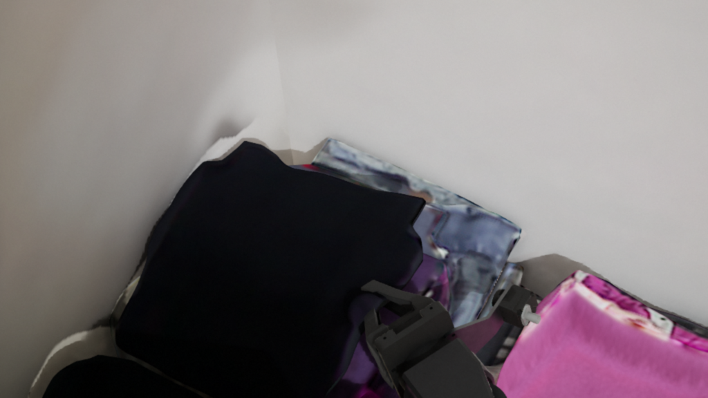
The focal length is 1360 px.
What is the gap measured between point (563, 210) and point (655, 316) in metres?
0.141

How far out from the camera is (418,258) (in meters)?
1.203

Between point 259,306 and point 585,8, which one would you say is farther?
point 259,306

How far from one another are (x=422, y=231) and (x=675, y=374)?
0.285 metres

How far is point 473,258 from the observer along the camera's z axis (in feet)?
4.268

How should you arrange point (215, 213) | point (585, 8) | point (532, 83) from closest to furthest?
point (585, 8) < point (532, 83) < point (215, 213)

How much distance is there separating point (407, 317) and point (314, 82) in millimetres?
344

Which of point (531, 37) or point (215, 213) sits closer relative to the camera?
point (531, 37)

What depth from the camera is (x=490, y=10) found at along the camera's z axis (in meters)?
1.159

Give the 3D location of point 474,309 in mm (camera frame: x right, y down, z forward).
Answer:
(113, 104, 1278)

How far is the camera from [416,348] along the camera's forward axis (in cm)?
110.7

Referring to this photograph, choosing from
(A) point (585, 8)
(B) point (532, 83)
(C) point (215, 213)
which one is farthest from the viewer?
(C) point (215, 213)

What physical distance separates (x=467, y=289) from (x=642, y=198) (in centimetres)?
19.2

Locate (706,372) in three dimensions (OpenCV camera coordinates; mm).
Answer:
(298, 147, 1151)

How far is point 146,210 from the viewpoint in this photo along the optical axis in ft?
4.296

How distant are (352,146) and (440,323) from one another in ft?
1.163

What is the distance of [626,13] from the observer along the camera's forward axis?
3.510 ft

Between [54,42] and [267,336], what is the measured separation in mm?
310

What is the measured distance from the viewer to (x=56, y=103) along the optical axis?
114.3cm

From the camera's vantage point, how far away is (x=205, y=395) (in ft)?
4.262

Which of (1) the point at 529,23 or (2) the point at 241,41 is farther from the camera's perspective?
(2) the point at 241,41

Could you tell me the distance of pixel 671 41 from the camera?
1.059 m

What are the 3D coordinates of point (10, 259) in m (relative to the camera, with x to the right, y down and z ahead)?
(-0.297, 0.052, 1.174)
